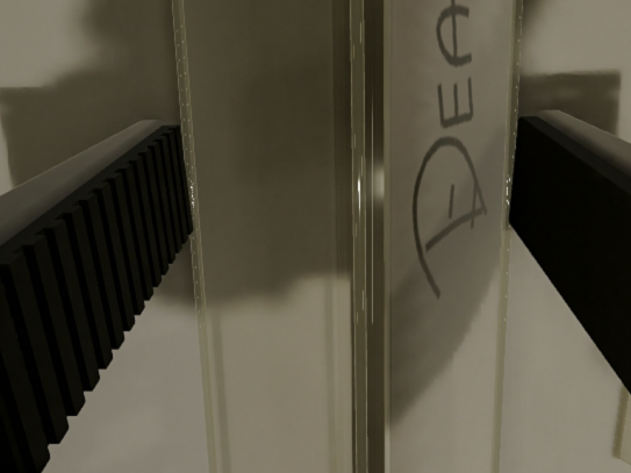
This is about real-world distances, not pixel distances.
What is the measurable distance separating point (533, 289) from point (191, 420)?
88 mm

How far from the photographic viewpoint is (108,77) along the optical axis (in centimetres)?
12.6

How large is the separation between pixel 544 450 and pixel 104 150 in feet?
0.404

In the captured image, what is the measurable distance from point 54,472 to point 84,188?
10.9cm

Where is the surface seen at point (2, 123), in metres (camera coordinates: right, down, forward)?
(-0.068, -0.025, 0.129)

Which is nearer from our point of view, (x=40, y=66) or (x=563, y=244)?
(x=563, y=244)

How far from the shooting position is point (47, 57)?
12.6cm

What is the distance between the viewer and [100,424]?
0.477ft

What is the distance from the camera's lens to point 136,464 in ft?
0.484

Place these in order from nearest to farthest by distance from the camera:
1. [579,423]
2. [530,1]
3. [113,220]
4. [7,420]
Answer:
1. [7,420]
2. [113,220]
3. [530,1]
4. [579,423]

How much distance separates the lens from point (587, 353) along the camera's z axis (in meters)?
0.136

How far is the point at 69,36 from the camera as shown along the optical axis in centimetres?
12.4

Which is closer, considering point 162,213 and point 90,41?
point 162,213

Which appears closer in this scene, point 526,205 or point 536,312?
point 526,205

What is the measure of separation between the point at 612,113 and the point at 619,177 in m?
0.065

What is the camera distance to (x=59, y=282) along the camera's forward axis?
6.1cm

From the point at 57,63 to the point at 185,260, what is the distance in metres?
0.050

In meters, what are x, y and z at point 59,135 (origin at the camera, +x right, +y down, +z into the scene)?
(-0.056, -0.022, 0.129)

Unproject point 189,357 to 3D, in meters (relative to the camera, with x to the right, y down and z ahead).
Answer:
(-0.030, 0.029, 0.140)

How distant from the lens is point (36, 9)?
123 mm

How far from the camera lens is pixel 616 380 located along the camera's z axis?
13.7cm

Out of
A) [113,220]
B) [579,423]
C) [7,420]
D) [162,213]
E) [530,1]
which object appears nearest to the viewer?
[7,420]
